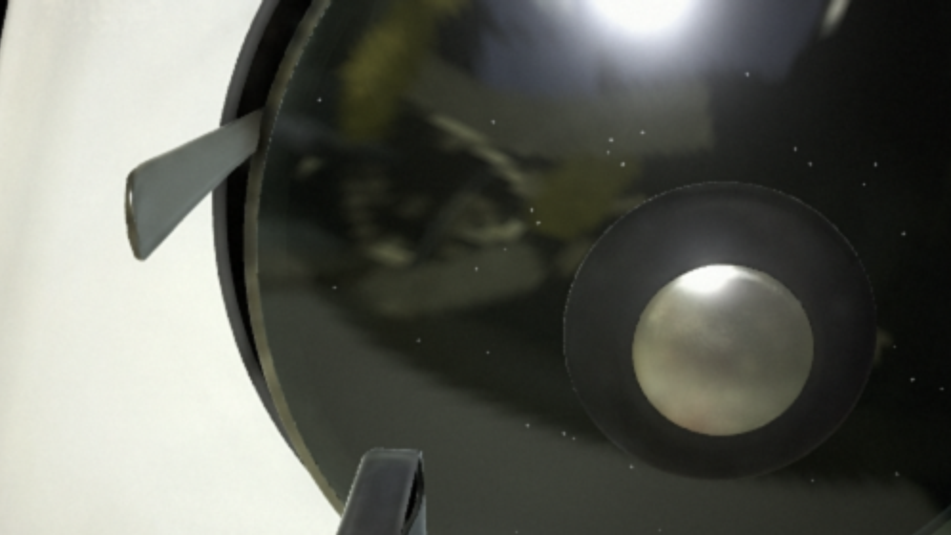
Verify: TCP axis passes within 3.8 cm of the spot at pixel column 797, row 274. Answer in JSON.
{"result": true}

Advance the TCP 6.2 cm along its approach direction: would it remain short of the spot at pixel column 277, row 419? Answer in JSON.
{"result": true}

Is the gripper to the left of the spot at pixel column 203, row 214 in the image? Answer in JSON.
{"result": false}

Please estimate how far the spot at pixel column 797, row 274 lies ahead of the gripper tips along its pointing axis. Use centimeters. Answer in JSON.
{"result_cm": 5.7}

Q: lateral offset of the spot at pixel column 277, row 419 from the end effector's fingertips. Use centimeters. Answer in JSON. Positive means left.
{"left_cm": 8.5}

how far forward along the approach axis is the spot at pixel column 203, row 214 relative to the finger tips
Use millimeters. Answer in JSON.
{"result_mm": 225}

